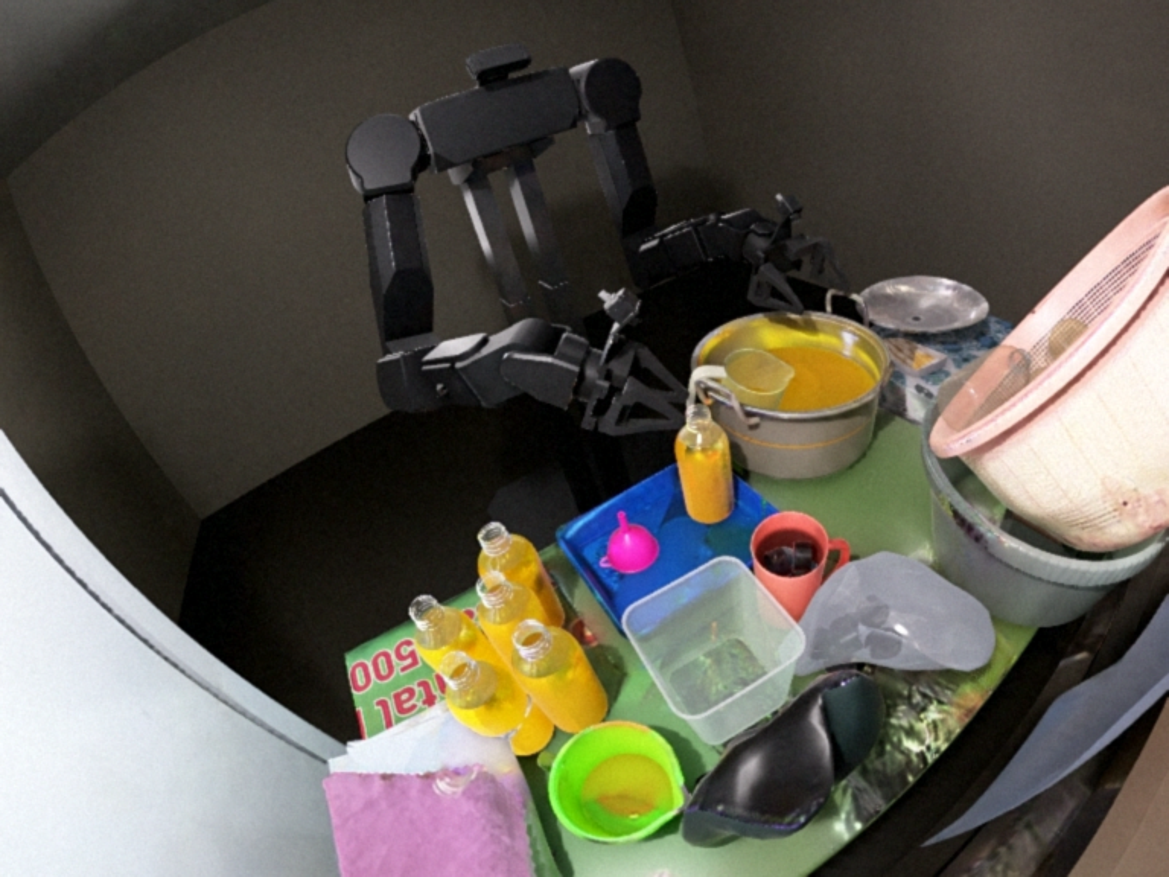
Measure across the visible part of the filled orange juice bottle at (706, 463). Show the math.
Real span ≈ 6.0 cm
Endpoints: (679, 466), (730, 461)
Span in the image = sqrt((730 - 679)^2 + (466 - 461)^2) = 51 px
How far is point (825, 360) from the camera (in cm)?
70.4
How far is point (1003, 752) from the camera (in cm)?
50.8
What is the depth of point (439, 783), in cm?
35.2
